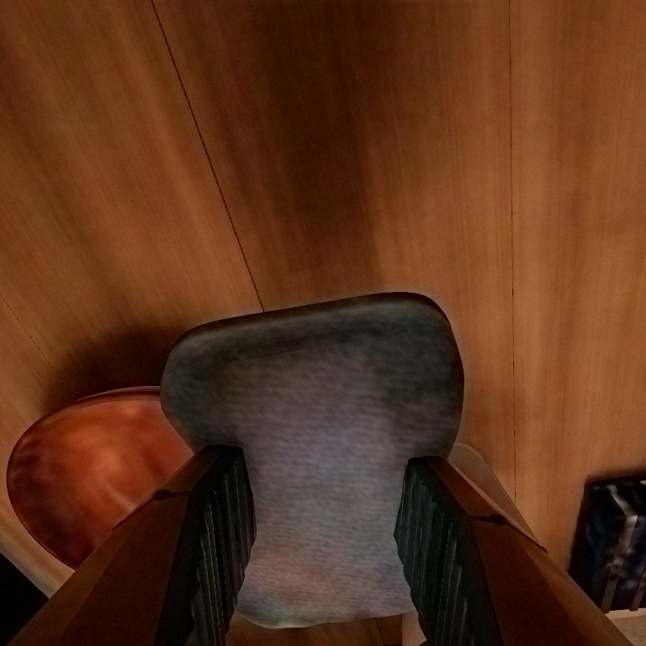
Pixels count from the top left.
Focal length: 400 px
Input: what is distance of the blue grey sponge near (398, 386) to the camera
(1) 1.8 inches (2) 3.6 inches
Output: (2) 3.6 inches
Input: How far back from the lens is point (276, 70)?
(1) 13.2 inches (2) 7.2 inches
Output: (2) 7.2 inches
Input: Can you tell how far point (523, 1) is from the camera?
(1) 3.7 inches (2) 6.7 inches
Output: (2) 6.7 inches
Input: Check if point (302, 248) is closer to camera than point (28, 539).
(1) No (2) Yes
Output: (2) Yes
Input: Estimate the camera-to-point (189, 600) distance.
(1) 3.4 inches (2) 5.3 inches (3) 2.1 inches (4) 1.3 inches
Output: (3) 2.1 inches
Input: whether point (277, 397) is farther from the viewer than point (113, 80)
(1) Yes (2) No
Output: (2) No
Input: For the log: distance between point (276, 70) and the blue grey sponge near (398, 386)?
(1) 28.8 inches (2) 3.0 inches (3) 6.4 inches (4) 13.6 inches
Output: (3) 6.4 inches
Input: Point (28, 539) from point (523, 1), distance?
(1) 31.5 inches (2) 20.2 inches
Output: (2) 20.2 inches
